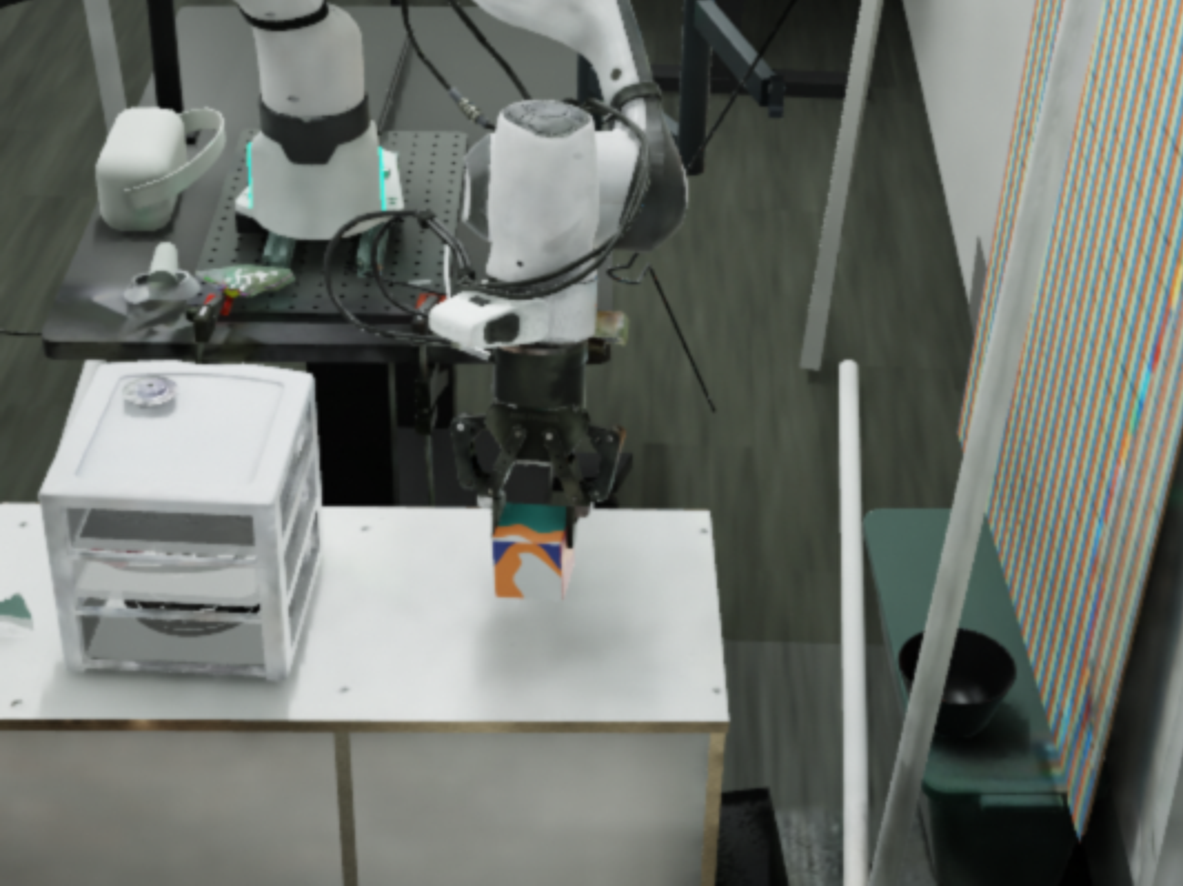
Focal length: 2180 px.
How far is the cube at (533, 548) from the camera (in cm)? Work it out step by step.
Actual size ≈ 7.8 cm
Opposite edges: (530, 599), (536, 504)
Apparent size = √((536 − 530)² + (599 − 504)²) = 95 px
Distance = focal length × actual size ÷ apparent size = 2180 × 7.8 ÷ 95 = 179.0 cm
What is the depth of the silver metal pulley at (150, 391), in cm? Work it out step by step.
Actual size ≈ 4.3 cm
Opposite edges: (122, 391), (177, 391)
Apparent size = 177 − 122 = 55 px
Distance = focal length × actual size ÷ apparent size = 2180 × 4.3 ÷ 55 = 170.4 cm
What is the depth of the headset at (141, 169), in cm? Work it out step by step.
Actual size ≈ 12.3 cm
Opposite edges: (95, 169), (208, 169)
Apparent size = 208 − 95 = 113 px
Distance = focal length × actual size ÷ apparent size = 2180 × 12.3 ÷ 113 = 237.3 cm
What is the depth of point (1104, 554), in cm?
254.2
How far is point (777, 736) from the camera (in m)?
3.007
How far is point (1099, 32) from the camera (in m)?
2.645
